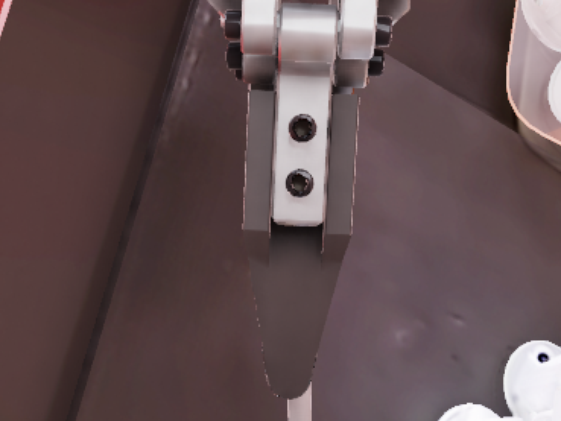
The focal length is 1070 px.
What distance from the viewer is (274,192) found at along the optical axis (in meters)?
0.198

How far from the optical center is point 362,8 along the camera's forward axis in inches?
7.31

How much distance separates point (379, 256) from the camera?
349 mm

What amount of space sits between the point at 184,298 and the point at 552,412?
0.409 ft

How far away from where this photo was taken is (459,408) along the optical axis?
344 millimetres

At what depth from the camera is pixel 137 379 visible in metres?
0.297

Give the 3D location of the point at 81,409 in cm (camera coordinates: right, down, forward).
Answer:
(-5.4, 5.4, 28.7)

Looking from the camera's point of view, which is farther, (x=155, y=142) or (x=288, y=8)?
(x=155, y=142)

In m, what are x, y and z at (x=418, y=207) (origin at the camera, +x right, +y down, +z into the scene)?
(0.046, -0.001, 0.362)

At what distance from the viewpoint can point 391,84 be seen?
1.217 feet

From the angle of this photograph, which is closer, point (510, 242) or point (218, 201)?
point (218, 201)

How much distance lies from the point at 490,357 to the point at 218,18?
0.143m

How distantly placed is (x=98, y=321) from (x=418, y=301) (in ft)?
0.356

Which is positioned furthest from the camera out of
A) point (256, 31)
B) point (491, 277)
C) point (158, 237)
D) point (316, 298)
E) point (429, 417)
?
point (491, 277)

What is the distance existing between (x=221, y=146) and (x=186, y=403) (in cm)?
8.0

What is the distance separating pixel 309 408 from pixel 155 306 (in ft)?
0.308

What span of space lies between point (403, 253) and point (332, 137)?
162 millimetres

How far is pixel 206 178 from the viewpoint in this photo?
0.325 metres

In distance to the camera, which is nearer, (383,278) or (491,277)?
(383,278)

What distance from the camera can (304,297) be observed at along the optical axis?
0.679 feet

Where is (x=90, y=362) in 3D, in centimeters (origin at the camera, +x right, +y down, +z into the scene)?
(-5.3, 4.2, 29.4)

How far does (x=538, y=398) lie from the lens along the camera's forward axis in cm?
35.5

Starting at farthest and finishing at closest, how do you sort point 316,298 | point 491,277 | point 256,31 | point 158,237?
point 491,277 → point 158,237 → point 316,298 → point 256,31
